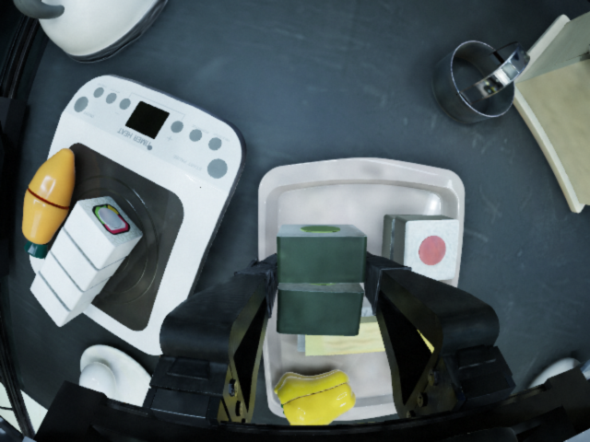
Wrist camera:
From the viewpoint of this photo, the cucumber sushi slice near (334, 259) is 11.9 centimeters away.
Of the round metal kitchenware near (496, 61) and the surface at (19, 346), the more distant from the viewpoint is the surface at (19, 346).
The depth gap between the surface at (340, 170) and the farther surface at (5, 300) is 4.5 centimeters.
The white sushi slice near (66, 295) is at a depth of 15.2 centimeters.
Taking depth into account, the surface at (289, 69) and the white sushi slice near (66, 295) are 21.8 centimeters apart.
